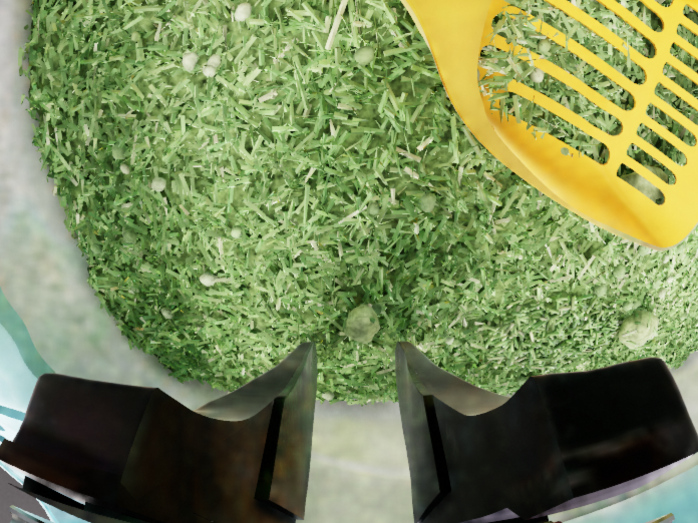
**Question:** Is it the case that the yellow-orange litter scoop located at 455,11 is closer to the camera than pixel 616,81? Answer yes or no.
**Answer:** yes

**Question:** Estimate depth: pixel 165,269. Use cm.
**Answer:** 13.6 centimetres

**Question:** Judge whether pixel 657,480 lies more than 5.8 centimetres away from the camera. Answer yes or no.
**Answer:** yes

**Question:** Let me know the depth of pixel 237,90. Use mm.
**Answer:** 96 millimetres

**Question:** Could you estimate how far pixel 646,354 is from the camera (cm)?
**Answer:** 17.0 centimetres

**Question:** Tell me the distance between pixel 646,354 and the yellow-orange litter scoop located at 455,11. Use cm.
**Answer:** 22.9 centimetres

